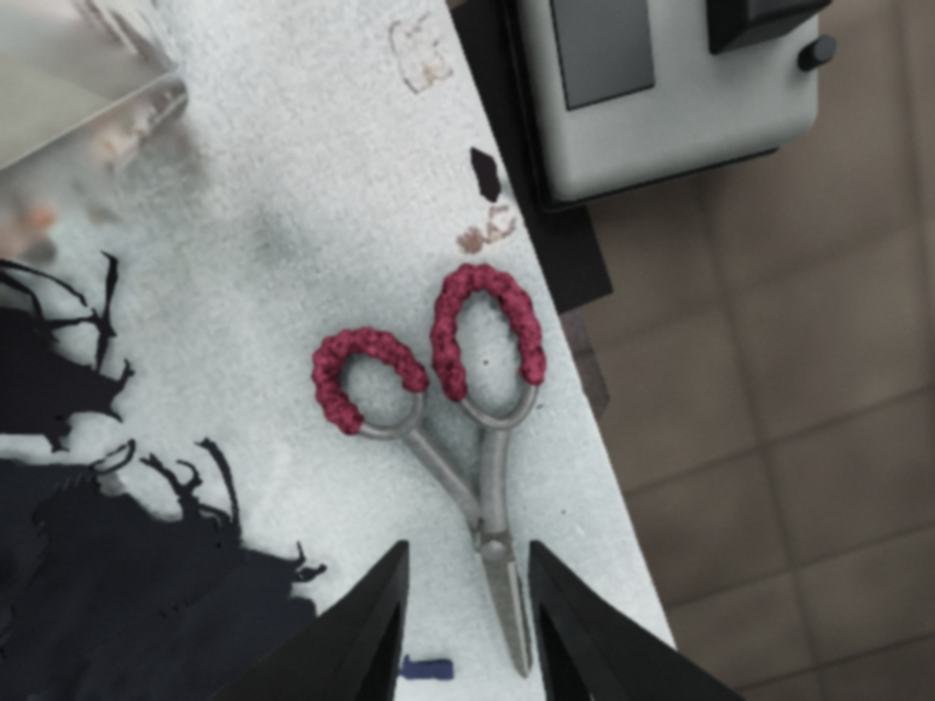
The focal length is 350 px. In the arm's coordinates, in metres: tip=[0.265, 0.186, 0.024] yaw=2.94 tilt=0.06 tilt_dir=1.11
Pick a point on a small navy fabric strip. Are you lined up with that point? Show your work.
Small navy fabric strip: at (411, 667)
Going straight down, the gripper lands at: (469, 455)
Error right in the image ≈ -0.030 m
Error up in the image ≈ -0.123 m
Image right, in the arm's axes = (cos(yaw), sin(yaw)) = (cos(2.94), sin(2.94)) = (-0.980, 0.200)
Image up, in the arm's axes = (-sin(yaw), cos(yaw)) = (-0.200, -0.980)
Move = error right × image right + error up × image up = -0.030 × (-0.980, 0.200) + (-0.123) × (-0.200, -0.980) = (0.054, 0.115) m
Goal = tip + move = (0.265, 0.186) + (0.054, 0.115) = (0.319, 0.301) m
Length of the move = √(0.054² + 0.115²) = 0.127 m
Lined up (within 0.02 m)? 0.127 ≥ 0.02, so no
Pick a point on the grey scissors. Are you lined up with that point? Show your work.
Grey scissors: at (506, 596)
Going straight down, the gripper lands at: (469, 455)
Error right in the image ≈ 0.018 m
Error up in the image ≈ -0.071 m
Image right, in the arm's axes = (cos(yaw), sin(yaw)) = (cos(2.94), sin(2.94)) = (-0.980, 0.200)
Image up, in the arm's axes = (-sin(yaw), cos(yaw)) = (-0.200, -0.980)
Move = error right × image right + error up × image up = 0.018 × (-0.980, 0.200) + (-0.071) × (-0.200, -0.980) = (-0.003, 0.073) m
Goal = tip + move = (0.265, 0.186) + (-0.003, 0.073) = (0.262, 0.259) m
Length of the move = √((-0.003)² + 0.073²) = 0.073 m
Lined up (within 0.02 m)? 0.073 ≥ 0.02, so no
